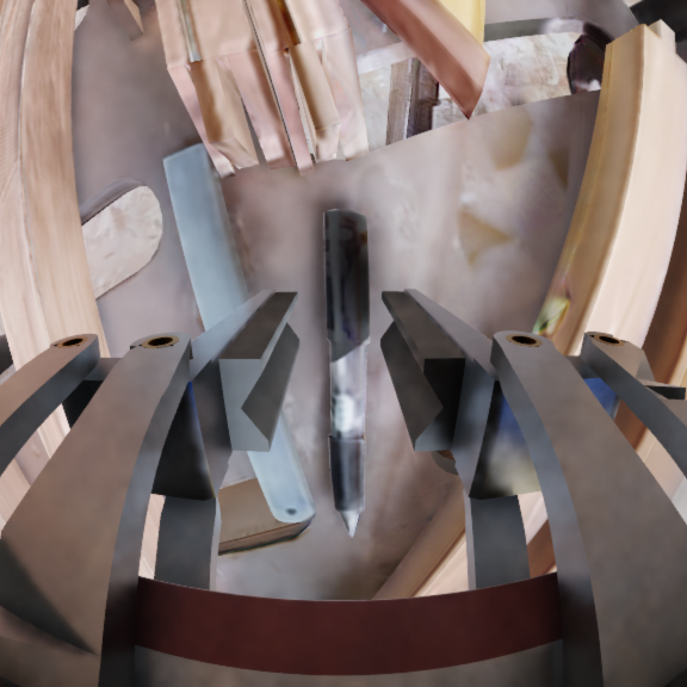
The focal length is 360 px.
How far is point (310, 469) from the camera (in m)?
0.154
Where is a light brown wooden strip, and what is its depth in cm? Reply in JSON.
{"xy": [631, 173], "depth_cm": 8.9}
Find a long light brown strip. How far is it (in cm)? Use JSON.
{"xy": [18, 199], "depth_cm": 9.3}
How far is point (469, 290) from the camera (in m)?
0.133
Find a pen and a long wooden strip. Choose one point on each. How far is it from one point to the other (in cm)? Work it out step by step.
Pen: at (347, 235), depth ~ 11.9 cm
Long wooden strip: at (205, 29), depth ~ 8.0 cm
Gap across the image ~ 7.9 cm
Depth gap = 11.9 - 8.0 = 3.9 cm
Distance = sqrt(gap across the image**2 + depth gap**2) = sqrt(7.9**2 + 3.9**2) = 8.8 cm
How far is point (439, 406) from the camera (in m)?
0.064
